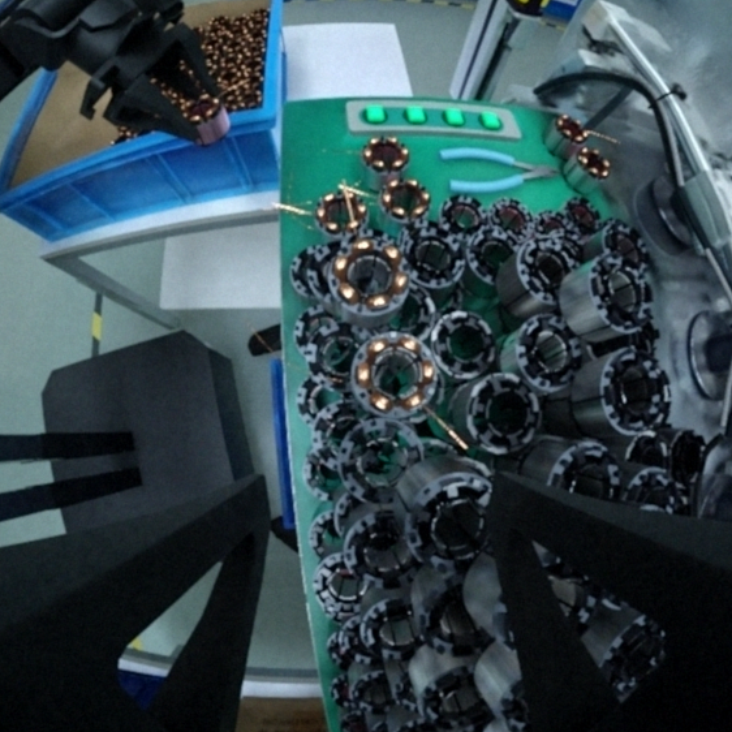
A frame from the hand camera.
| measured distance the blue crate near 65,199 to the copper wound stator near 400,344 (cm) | 57.3 |
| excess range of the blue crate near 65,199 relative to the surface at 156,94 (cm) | 20.3 |
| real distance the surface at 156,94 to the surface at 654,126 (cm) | 56.8 |
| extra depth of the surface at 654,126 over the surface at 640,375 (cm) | 19.1 |
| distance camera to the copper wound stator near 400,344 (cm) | 15.9 |
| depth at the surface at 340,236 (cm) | 24.0 |
